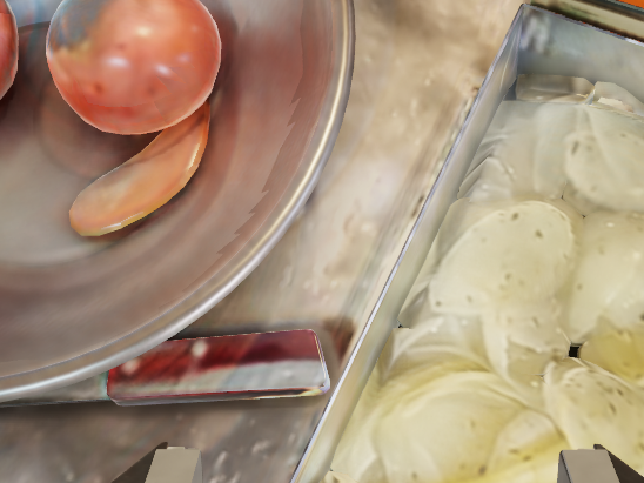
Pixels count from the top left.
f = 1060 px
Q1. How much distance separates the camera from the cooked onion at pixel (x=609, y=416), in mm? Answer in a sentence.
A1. The camera sees the cooked onion at pixel (x=609, y=416) at a depth of 353 mm.

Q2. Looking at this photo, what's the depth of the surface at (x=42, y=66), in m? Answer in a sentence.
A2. From the viewpoint of this photo, the surface at (x=42, y=66) is 0.454 m away.

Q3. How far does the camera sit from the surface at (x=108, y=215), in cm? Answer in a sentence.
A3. The camera is separated from the surface at (x=108, y=215) by 41.6 cm.

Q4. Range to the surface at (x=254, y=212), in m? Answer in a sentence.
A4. The distance between the lens and the surface at (x=254, y=212) is 0.370 m.

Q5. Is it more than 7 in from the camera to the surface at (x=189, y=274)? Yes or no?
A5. Yes.

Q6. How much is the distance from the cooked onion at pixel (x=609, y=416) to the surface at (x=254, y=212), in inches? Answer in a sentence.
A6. A straight line from the cooked onion at pixel (x=609, y=416) to the surface at (x=254, y=212) would be 5.5 in long.

